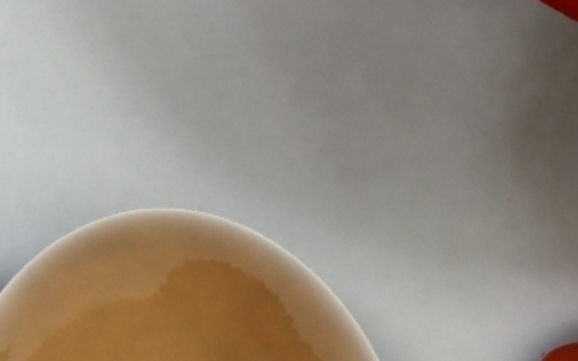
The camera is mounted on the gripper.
### how far away is point <436, 279> from point <351, 325>
In cm, please. Tell me briefly.
It's about 8.4 centimetres.

### What's the as-the-crow-flies distance from point <398, 224> to point <491, 281>, in cm? Tell me briefly.
roughly 2.0 centimetres

### More than 40 centimetres between the camera and point <344, 271>?
no

### Find the distance between point <219, 169> and the camera. In cm, please. Tell me briefly.
Somewhere near 16.1 centimetres.

### For my depth test, please say which of point <351, 325> and point <91, 181> is the farther object. Tell me briefly.
Probably point <91, 181>.

### Tell me the distance between the camera and point <491, 281>. In cm, please. Tell me briefly.
It's 17.9 centimetres away.

### Estimate depth: point <436, 279>. In cm, please. Tell me briefly.
Its depth is about 17.7 centimetres.

### Length of the straight line joining point <219, 169> and point <344, 271>, in cm? Tell me briefly.
Straight line: 2.8 centimetres.

